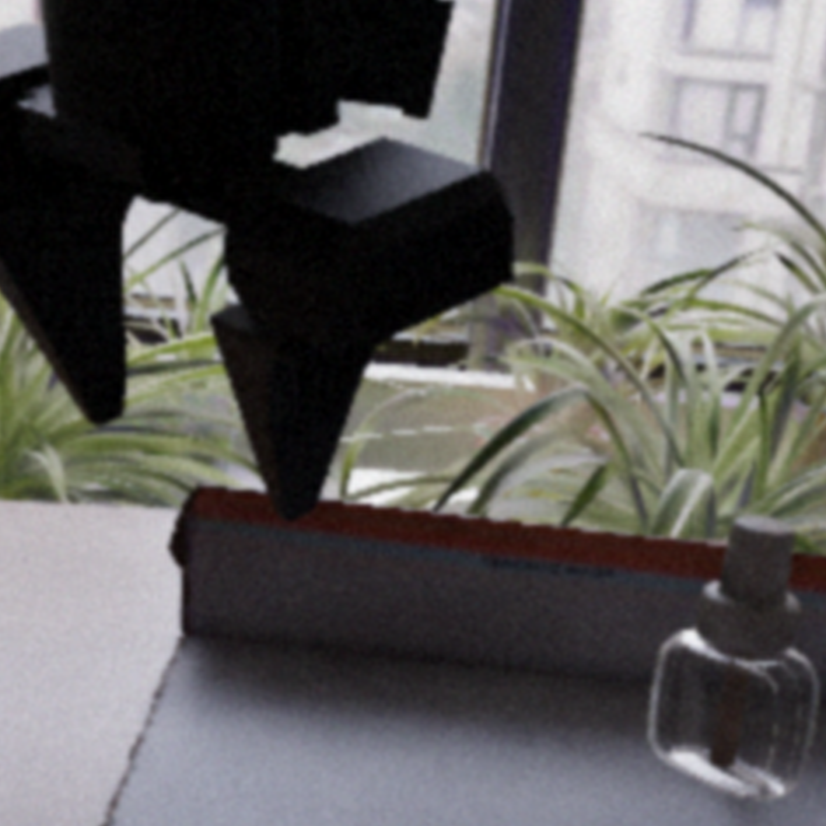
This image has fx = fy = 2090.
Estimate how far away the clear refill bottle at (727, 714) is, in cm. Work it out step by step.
True size ≈ 4.6 cm
Opposite edges: (651, 696), (811, 735)
Apparent size = √((811 - 651)² + (735 - 696)²) = 165 px
Depth = focal length × true size / apparent size = 2090 × 4.6 / 165 = 58.3 cm
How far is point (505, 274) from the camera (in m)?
0.494
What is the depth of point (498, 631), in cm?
65.9
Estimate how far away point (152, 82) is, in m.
0.491
